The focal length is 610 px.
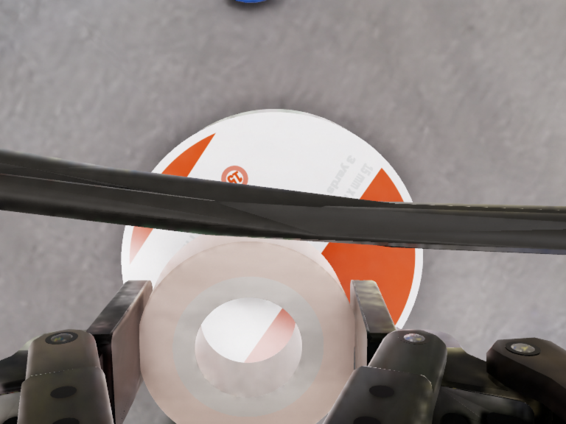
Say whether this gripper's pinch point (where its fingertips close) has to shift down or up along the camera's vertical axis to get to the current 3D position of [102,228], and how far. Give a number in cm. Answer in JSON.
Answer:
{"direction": "up", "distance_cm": 2.2}

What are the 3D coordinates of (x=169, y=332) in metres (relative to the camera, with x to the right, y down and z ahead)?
(-0.027, 0.029, 0.144)

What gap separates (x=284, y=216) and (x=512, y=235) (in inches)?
0.92

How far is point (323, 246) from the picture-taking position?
19.9 centimetres

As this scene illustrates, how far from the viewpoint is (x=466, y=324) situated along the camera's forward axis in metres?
0.236

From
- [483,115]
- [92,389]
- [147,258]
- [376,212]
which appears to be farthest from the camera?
[483,115]

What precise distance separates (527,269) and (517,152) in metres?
0.046

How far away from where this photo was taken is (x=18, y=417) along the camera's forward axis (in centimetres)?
8.0

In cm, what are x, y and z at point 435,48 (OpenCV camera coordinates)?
(5.4, -5.8, 21.3)

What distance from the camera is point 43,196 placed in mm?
64

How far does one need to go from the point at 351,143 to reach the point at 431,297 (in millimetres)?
76

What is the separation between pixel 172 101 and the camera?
212mm

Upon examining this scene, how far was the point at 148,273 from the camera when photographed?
0.646ft

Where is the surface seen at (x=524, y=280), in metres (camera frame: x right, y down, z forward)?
(0.093, 0.026, 0.233)

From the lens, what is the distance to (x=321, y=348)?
0.147m

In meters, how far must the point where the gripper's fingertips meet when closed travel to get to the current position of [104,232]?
0.083

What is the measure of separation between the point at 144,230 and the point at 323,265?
7.2 cm

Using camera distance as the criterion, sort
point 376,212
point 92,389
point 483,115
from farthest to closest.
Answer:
point 483,115 → point 92,389 → point 376,212

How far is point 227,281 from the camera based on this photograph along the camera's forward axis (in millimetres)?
142

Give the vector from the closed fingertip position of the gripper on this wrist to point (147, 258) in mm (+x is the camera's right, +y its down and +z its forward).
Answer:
(-35, -12, 33)

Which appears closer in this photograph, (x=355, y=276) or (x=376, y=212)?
(x=376, y=212)

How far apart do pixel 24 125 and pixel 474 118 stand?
159mm

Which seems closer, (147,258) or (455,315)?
(147,258)

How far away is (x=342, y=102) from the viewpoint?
0.705 feet

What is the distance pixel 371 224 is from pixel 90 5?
0.174 metres

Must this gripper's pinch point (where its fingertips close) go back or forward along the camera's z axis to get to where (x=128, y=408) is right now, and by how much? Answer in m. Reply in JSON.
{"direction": "back", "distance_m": 0.028}

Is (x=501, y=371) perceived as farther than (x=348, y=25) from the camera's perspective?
No
